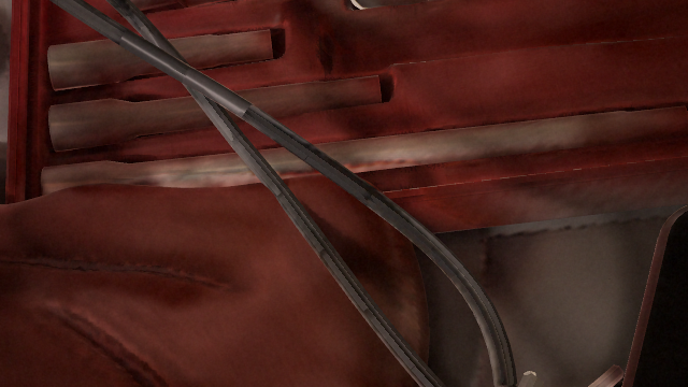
Input: Work out how far the long steel extension bar at column 513, row 142 is from the camera's viewpoint.
A: 1.212 m B: 0.344 m C: 0.523 m D: 0.797 m
Output: B: 0.344 m
Input: If I'm looking through this camera, how far away is pixel column 225, row 311?
A: 0.187 m B: 0.113 m C: 0.311 m
Output: C: 0.311 m
Input: Using depth, how far is pixel column 512, row 194 from the long steel extension bar at column 513, row 142 in m?
Output: 0.012 m
Input: Distance, pixel column 423, row 158 to pixel column 225, row 311?
A: 0.016 m B: 0.061 m C: 0.025 m D: 0.039 m
Output: B: 0.061 m
Input: How far does pixel column 461, row 363 sit from pixel column 155, row 76?
A: 0.424 m B: 0.205 m C: 0.099 m D: 0.048 m
Output: C: 0.099 m
Input: Would you say pixel column 573, row 373 sits under 0.56 m away from the camera?
A: Yes B: No
Output: A: Yes
